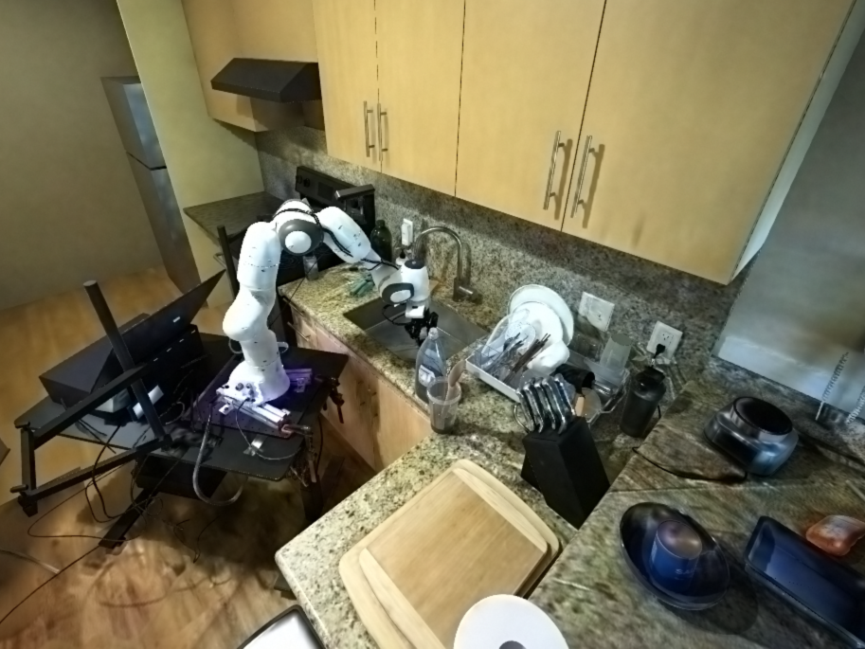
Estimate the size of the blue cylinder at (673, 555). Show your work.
Real size ≈ 12.6 cm
Edge pixels: (663, 586), (684, 524)
Apparent size = sqrt((684 - 663)^2 + (586 - 524)^2) = 65 px
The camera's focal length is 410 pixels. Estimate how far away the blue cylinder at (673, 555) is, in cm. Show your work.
Depth = focal length * real size / apparent size = 410 * 12.6 / 65 = 79.5 cm
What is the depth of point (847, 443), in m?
1.050
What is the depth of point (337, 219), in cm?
118.2
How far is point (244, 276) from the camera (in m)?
1.194
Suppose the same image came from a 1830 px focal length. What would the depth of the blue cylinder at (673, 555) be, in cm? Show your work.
Depth = focal length * real size / apparent size = 1830 * 12.6 / 65 = 354.7 cm
